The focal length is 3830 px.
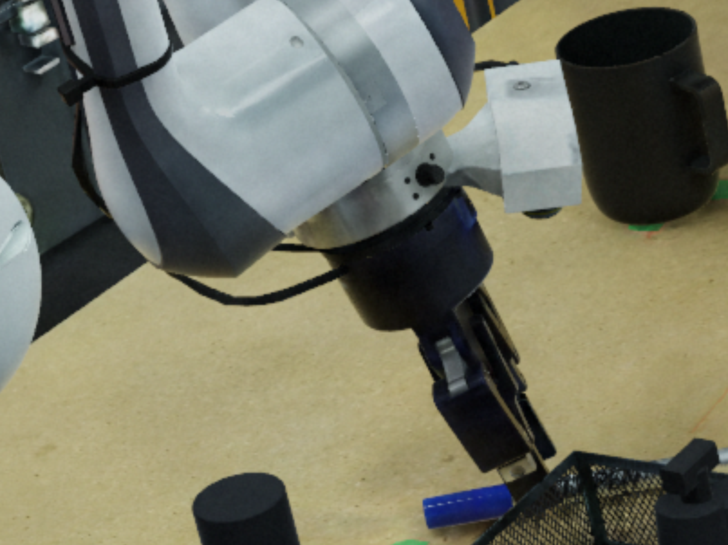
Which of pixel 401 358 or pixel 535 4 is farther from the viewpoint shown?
pixel 535 4

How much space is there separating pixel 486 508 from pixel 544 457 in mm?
44

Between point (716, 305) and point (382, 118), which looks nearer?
point (382, 118)

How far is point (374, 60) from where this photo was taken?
1703mm

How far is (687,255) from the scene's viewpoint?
7.104 ft

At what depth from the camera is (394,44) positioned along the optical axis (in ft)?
5.596

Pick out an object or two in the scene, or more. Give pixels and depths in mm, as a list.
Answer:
- black cup (669,107): 2168 mm

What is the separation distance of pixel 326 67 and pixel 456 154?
0.173 m

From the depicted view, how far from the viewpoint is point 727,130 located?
2.162m

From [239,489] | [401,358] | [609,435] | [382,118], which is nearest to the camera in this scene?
[239,489]

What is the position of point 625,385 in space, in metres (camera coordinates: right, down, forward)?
(0.140, 0.060, 2.043)

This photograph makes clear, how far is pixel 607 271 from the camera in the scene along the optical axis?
2169 mm

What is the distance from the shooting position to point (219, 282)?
2.268 metres

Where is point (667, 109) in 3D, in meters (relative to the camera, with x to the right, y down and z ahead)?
(0.172, -0.093, 2.168)

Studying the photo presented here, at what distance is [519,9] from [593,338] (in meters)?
0.493

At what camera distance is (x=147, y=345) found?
2213 mm

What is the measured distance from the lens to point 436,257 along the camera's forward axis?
1.845m

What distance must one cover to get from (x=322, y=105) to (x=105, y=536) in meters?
0.403
